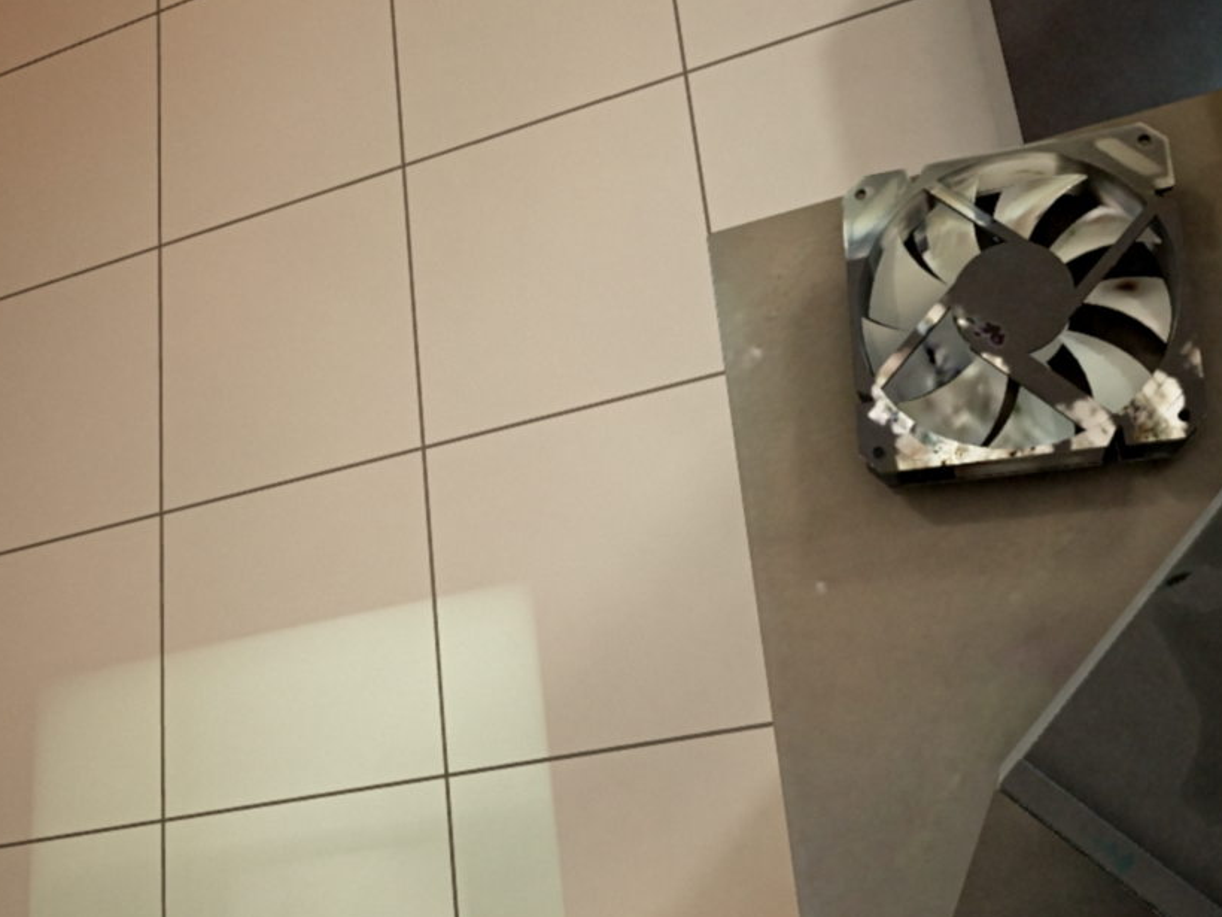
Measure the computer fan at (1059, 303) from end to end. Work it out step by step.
Physical size ≈ 12.2 cm
Edges: (851, 333), (1189, 285)
Size in pixels = √((1189 − 851)² + (333 − 285)²) = 341 px
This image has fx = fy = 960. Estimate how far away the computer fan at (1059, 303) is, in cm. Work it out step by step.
Distance = focal length × physical size ÷ size in pixels = 960 × 12.2 ÷ 341 = 34.3 cm
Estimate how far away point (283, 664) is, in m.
1.339
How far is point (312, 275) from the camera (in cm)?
145.2
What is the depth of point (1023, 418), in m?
0.352
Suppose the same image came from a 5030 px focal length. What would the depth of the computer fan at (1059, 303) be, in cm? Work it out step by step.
Distance = focal length × physical size ÷ size in pixels = 5030 × 12.2 ÷ 341 = 180.0 cm
